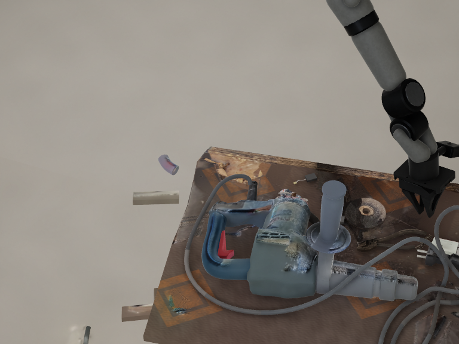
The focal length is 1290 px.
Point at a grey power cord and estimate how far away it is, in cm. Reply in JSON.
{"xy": [440, 257], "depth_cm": 247.3}
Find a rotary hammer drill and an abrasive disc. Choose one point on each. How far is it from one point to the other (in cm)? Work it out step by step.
Rotary hammer drill: pixel (280, 264), depth: about 244.9 cm
Abrasive disc: pixel (369, 221), depth: about 261.6 cm
Gap across the image: about 20.3 cm
Depth gap = 261.6 - 244.9 = 16.7 cm
Straight-line distance = sqrt(gap across the image^2 + depth gap^2) = sqrt(20.3^2 + 16.7^2) = 26.3 cm
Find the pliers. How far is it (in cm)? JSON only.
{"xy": [372, 246], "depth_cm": 256.1}
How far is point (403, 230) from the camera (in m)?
2.58
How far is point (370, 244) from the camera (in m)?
2.56
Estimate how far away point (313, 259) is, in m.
2.46
